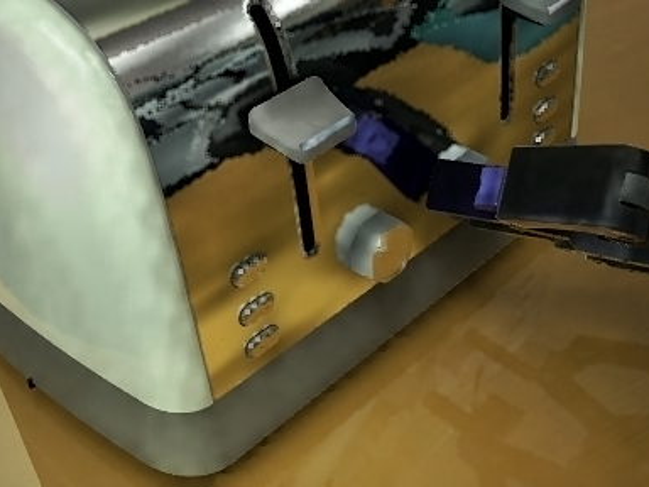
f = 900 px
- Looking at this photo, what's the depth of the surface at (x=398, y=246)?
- Approximately 362 mm
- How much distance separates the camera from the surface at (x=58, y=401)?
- Approximately 372 mm
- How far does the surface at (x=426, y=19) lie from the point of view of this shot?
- Approximately 340 mm
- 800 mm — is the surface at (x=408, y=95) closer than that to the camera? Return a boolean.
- True
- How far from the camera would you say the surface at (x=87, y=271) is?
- Approximately 309 mm
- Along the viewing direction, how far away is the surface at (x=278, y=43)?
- Approximately 306 mm
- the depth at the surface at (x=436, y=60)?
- Approximately 352 mm
